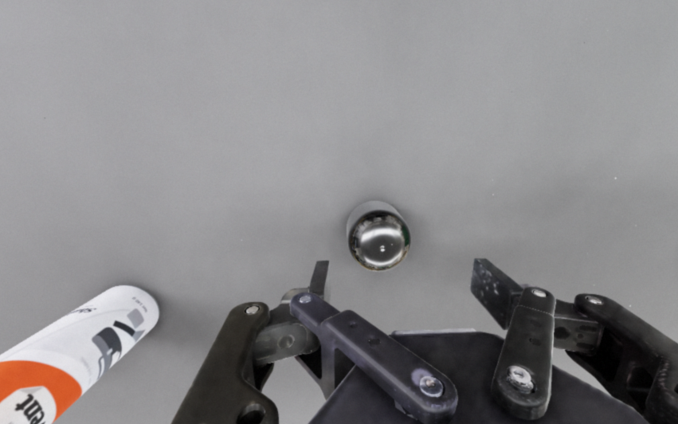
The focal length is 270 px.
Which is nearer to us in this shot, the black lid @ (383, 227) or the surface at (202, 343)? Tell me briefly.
Pretty sure it's the black lid @ (383, 227).
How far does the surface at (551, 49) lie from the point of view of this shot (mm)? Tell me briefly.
212mm from the camera.
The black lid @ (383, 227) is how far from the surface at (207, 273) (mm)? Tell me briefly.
Looks like 176mm.
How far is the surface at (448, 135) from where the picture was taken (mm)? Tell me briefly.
Around 230mm.
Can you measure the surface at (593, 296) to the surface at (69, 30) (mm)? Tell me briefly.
Roughly 364mm in a straight line.
